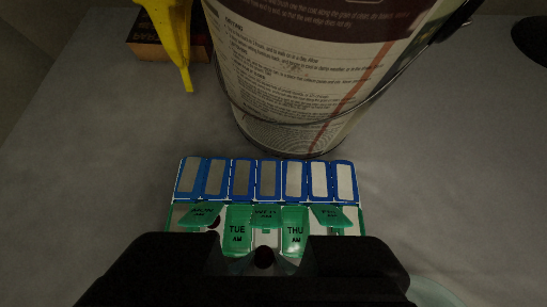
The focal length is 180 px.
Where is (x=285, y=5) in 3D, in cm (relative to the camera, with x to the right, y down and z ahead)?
(0.5, -5.9, 7.1)

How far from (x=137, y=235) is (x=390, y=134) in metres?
0.321

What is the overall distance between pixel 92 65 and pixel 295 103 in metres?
0.331

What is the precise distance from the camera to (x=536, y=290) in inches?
7.08

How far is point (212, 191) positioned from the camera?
0.172 meters

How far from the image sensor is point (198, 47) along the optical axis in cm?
25.2

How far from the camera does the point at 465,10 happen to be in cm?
8.4

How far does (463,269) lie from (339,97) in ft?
0.753

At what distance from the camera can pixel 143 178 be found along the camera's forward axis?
0.206 metres

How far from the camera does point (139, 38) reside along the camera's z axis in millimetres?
250

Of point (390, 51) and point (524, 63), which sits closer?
point (390, 51)

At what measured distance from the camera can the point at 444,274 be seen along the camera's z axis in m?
0.180

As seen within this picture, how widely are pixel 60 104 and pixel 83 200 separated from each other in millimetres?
147

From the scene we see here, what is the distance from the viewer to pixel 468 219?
20.3 centimetres

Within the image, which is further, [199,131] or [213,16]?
[199,131]

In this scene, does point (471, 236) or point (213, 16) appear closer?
point (213, 16)

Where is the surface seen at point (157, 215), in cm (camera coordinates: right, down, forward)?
(-12.4, 6.7, 19.1)
